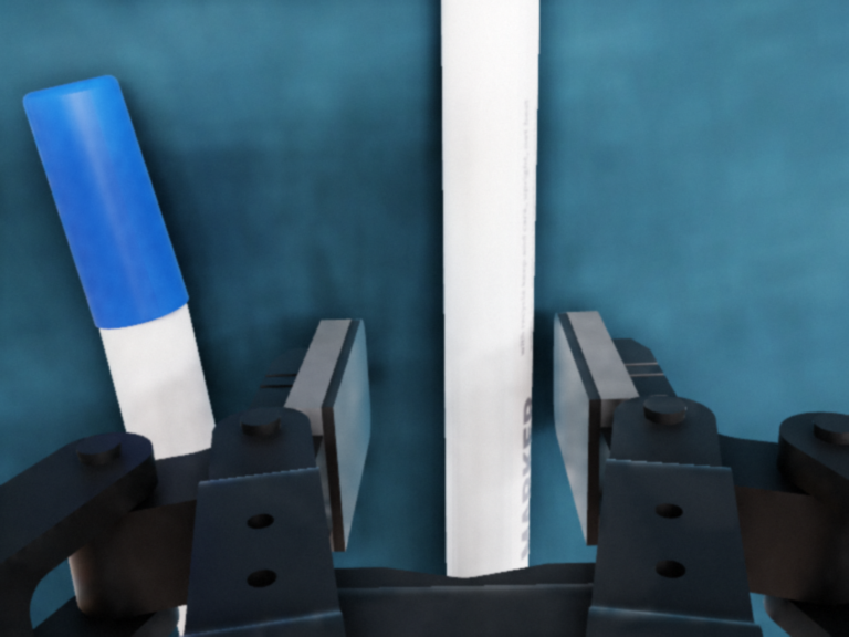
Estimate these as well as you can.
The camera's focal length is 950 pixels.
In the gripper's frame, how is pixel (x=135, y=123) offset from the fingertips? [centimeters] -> 5.4 cm to the left, then 4.0 cm up, then 1.3 cm forward.
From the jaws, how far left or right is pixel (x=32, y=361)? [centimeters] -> 7.6 cm to the left.
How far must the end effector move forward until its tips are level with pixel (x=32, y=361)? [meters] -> 0.012 m.
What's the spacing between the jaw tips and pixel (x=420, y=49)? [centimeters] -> 5.4 cm.
